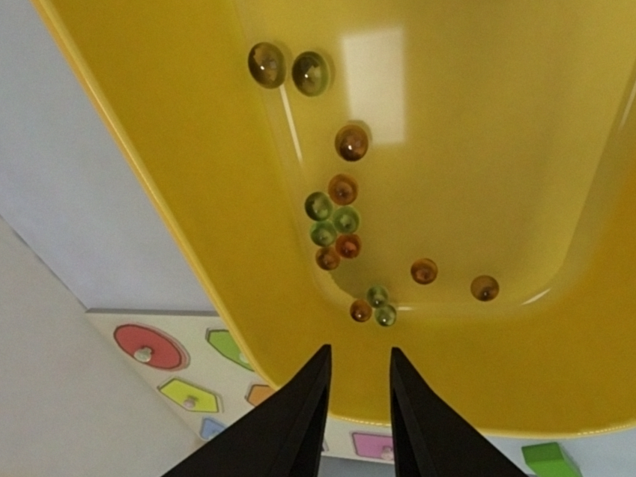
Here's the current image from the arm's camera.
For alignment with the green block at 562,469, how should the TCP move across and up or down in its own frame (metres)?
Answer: right by 0.165 metres / down by 0.165 metres
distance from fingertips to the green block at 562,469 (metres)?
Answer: 0.240 metres
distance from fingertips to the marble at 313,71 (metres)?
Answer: 0.101 metres
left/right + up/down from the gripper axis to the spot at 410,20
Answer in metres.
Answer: right by 0.013 metres / up by 0.112 metres
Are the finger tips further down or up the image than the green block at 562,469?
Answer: up
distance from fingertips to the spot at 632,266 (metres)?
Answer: 0.108 metres
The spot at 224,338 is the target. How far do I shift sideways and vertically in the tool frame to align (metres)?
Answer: left by 0.097 metres / down by 0.050 metres
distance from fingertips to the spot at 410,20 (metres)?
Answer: 0.117 metres
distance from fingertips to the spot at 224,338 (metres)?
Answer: 0.128 metres
